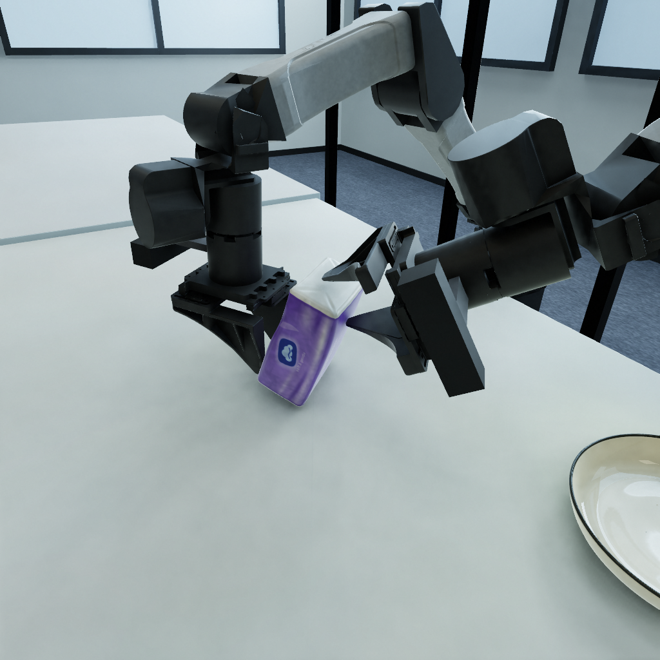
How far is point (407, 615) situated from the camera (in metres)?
0.34

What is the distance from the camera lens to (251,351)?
1.789 feet

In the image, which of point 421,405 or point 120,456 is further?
point 421,405

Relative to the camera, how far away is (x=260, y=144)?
0.45m

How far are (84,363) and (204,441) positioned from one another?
213 millimetres

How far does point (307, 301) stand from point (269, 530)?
0.20 m

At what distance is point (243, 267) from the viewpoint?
0.51 meters

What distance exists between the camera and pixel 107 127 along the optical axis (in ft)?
6.36

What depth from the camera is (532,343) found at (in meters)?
0.65

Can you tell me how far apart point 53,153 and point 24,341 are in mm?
1144

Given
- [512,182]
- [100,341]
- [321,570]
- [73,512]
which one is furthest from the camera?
[100,341]

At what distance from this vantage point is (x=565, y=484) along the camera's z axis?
44.8 cm

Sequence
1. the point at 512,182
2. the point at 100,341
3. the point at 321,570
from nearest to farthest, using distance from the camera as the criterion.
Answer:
the point at 512,182 → the point at 321,570 → the point at 100,341

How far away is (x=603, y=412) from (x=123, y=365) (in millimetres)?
539

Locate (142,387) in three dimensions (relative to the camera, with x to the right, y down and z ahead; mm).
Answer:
(-208, 64, 558)

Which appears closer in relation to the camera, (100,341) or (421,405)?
(421,405)

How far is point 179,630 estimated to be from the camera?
333 millimetres

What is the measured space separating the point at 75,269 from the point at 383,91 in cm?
56.3

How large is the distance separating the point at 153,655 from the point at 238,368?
1.041 feet

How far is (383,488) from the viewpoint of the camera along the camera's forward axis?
0.44 m

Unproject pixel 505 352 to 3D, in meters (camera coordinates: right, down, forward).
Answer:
(0.220, 0.028, 0.632)

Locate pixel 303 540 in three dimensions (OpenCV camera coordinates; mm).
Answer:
(-21, 164, 394)

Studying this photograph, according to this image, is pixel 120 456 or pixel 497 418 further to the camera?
pixel 497 418
